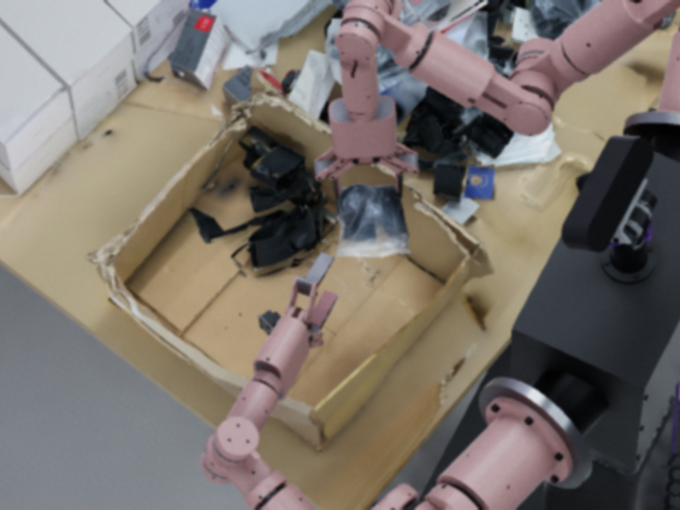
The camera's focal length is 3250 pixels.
> What depth does the camera see the clear bag at pixel (x=360, y=235) at (cm)? Just the number.
444
> From the camera's point of view, which is nearer: the folded black strap at pixel (x=284, y=237) or pixel (x=554, y=282)?
pixel (x=554, y=282)
> Tell me how far it is between pixel (x=97, y=286) and pixel (x=554, y=282). Give it in cm. Just the number.
101
> the depth at the white box at pixel (x=26, y=172) (cm)? Just the number.
478
> What distance is pixel (x=574, y=288) from the camera at (cm)? Just the number.
395
> Depth estimate for pixel (x=546, y=200), please. Give it in cm. Just the number.
478
> From the viewpoint of this shot, is pixel (x=97, y=286) under 1000 cm away? (Y/N)
Y
> From where this photo was taken, how far away is pixel (x=135, y=7) (cm)? Just the number.
475
